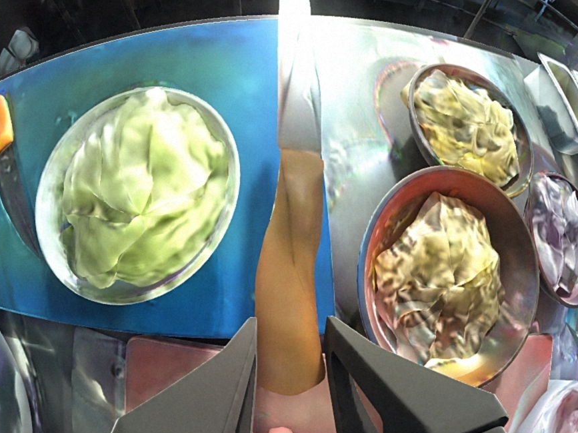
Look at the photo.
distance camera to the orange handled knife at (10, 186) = 0.224 m
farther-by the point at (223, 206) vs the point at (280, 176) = 0.056 m
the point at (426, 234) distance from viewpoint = 0.209 m
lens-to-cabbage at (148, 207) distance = 0.151 m
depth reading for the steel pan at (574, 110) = 0.305 m
